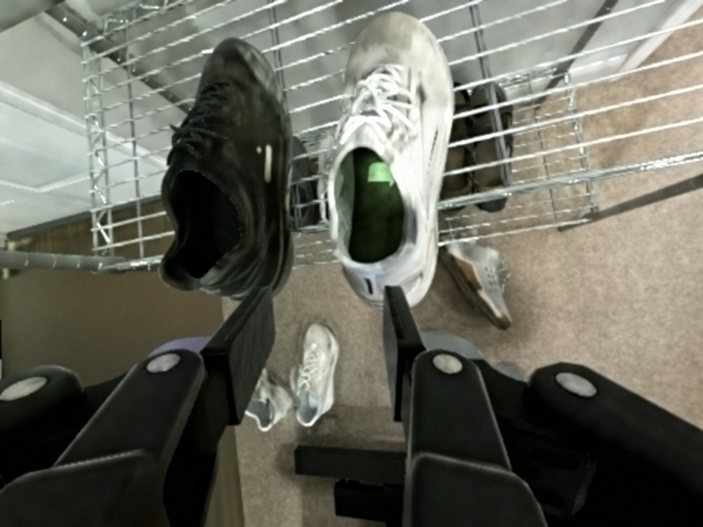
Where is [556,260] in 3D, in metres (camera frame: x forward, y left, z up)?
(0.775, -0.590, 0.010)

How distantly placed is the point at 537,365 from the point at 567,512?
920mm

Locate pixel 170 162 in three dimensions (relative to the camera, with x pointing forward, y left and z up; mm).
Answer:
(241, 161, 90)

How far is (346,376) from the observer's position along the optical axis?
35.34 inches

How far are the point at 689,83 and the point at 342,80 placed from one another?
935 mm

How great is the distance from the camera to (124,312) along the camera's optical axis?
112.8 cm

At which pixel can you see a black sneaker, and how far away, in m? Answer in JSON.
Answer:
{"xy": [224, 232], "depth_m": 0.312}

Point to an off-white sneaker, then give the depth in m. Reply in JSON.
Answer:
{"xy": [323, 393], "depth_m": 0.814}

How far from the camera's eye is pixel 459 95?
69.0 cm

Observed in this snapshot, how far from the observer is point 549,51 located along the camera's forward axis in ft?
2.11

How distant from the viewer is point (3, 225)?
3.906 ft

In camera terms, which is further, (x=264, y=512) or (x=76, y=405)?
(x=264, y=512)

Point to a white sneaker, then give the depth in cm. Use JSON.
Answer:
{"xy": [413, 131], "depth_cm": 21.7}

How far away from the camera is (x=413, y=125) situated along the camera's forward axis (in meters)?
0.22

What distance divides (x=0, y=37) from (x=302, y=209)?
0.59 meters

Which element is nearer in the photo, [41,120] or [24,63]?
[24,63]

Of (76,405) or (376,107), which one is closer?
(76,405)

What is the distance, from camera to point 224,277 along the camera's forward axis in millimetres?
245

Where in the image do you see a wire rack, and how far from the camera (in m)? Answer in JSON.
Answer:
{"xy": [663, 192], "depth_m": 0.445}

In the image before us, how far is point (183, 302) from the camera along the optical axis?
1062 millimetres

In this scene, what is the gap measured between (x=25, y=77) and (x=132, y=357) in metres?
0.99
